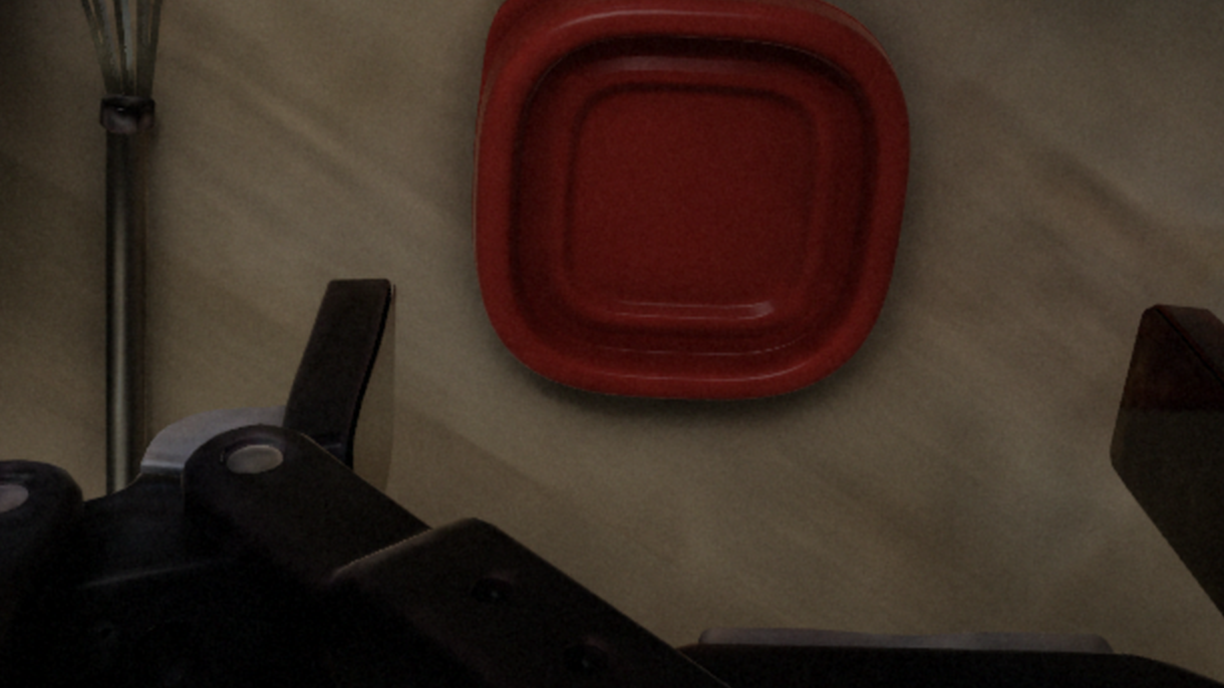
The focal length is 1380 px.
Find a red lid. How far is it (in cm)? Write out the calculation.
Position in the image: (629, 215)
Opposite edges: (473, 178), (904, 201)
Apparent size = sqrt((904 - 473)**2 + (201 - 178)**2) = 432 px
Physical size ~ 6.6 cm
Depth = focal length * physical size / apparent size = 1380 * 6.6 / 432 = 21.1 cm
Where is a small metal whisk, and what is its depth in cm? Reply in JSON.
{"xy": [125, 374], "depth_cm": 23.0}
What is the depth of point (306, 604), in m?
0.098
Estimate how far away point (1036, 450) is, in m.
0.246
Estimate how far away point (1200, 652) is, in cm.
26.5
